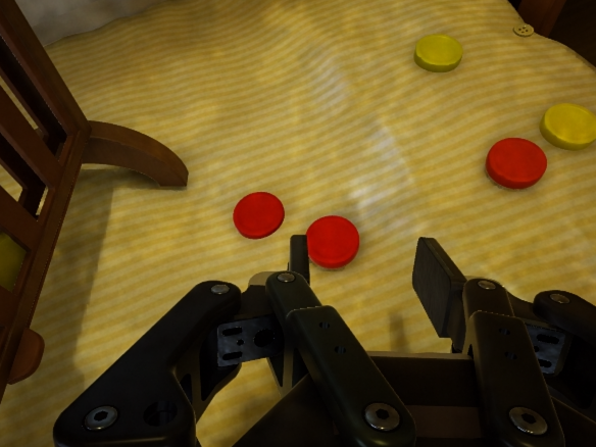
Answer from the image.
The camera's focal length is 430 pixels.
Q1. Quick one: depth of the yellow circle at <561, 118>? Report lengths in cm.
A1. 26 centimetres

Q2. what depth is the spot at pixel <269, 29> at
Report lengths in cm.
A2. 34 centimetres

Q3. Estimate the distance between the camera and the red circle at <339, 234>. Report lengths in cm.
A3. 25 centimetres

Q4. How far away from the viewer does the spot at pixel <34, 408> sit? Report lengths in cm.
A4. 23 centimetres

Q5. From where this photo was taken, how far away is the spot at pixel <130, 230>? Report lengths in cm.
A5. 28 centimetres

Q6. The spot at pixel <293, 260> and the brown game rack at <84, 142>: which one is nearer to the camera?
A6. The spot at pixel <293, 260>

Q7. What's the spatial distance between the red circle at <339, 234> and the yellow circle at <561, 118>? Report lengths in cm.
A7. 15 centimetres

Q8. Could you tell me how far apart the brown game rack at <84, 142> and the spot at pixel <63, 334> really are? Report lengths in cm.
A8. 11 centimetres

